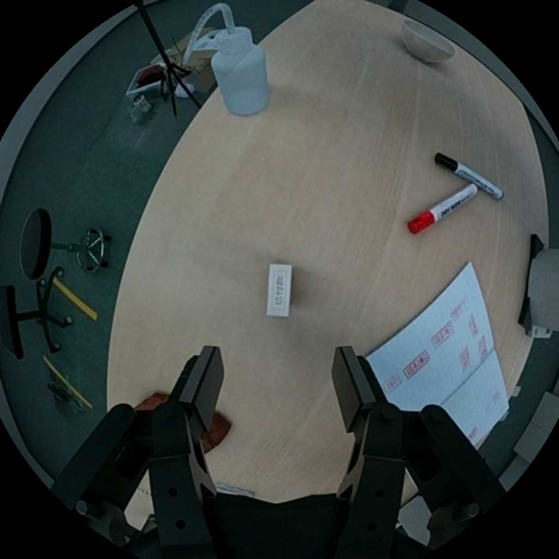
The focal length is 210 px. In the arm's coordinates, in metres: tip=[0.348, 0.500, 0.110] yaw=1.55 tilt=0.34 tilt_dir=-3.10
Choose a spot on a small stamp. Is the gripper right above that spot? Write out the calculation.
Small stamp: pixel (275, 303)
Spot straight below the gripper: (280, 319)
Error right in the picture: about -0.003 m
Error up in the picture: about 0.025 m
Picture right, in the arm's axes = (cos(yaw), sin(yaw)) = (cos(1.55), sin(1.55)) = (0.021, 1.000)
Picture up, in the arm's axes = (-sin(yaw), cos(yaw)) = (-1.000, 0.021)
Move = error right * picture right + error up * picture up = -0.003 * (0.021, 1.000) + 0.025 * (-1.000, 0.021) = (-0.025, -0.002) m
New position = tip + move = (0.348, 0.500) + (-0.025, -0.002) = (0.323, 0.498) m
Length of the move = sqrt((-0.025)^2 + (-0.002)^2) = 0.025 m
Lined up (within 0.02 m)? 0.025 >= 0.02, so no
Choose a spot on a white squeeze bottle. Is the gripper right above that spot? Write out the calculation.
White squeeze bottle: pixel (238, 89)
Spot straight below the gripper: (280, 319)
Error right in the picture: about -0.042 m
Error up in the picture: about 0.231 m
Picture right, in the arm's axes = (cos(yaw), sin(yaw)) = (cos(1.55), sin(1.55)) = (0.021, 1.000)
Picture up, in the arm's axes = (-sin(yaw), cos(yaw)) = (-1.000, 0.021)
Move = error right * picture right + error up * picture up = -0.042 * (0.021, 1.000) + 0.231 * (-1.000, 0.021) = (-0.232, -0.037) m
New position = tip + move = (0.348, 0.500) + (-0.232, -0.037) = (0.116, 0.463) m
Length of the move = sqrt((-0.232)^2 + (-0.037)^2) = 0.235 m
Lined up (within 0.02 m)? 0.235 >= 0.02, so no
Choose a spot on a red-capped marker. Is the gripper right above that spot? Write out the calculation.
Red-capped marker: pixel (469, 193)
Spot straight below the gripper: (280, 319)
Error right in the picture: about 0.240 m
Error up in the picture: about 0.149 m
Picture right, in the arm's axes = (cos(yaw), sin(yaw)) = (cos(1.55), sin(1.55)) = (0.021, 1.000)
Picture up, in the arm's axes = (-sin(yaw), cos(yaw)) = (-1.000, 0.021)
Move = error right * picture right + error up * picture up = 0.240 * (0.021, 1.000) + 0.149 * (-1.000, 0.021) = (-0.144, 0.243) m
New position = tip + move = (0.348, 0.500) + (-0.144, 0.243) = (0.204, 0.743) m
Length of the move = sqrt((-0.144)^2 + 0.243^2) = 0.282 m
Lined up (within 0.02 m)? 0.282 >= 0.02, so no
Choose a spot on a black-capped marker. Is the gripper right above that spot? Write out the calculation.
Black-capped marker: pixel (480, 182)
Spot straight below the gripper: (280, 319)
Error right in the picture: about 0.278 m
Error up in the picture: about 0.175 m
Picture right, in the arm's axes = (cos(yaw), sin(yaw)) = (cos(1.55), sin(1.55)) = (0.021, 1.000)
Picture up, in the arm's axes = (-sin(yaw), cos(yaw)) = (-1.000, 0.021)
Move = error right * picture right + error up * picture up = 0.278 * (0.021, 1.000) + 0.175 * (-1.000, 0.021) = (-0.169, 0.282) m
New position = tip + move = (0.348, 0.500) + (-0.169, 0.282) = (0.179, 0.782) m
Length of the move = sqrt((-0.169)^2 + 0.282^2) = 0.329 m
Lined up (within 0.02 m)? 0.329 >= 0.02, so no
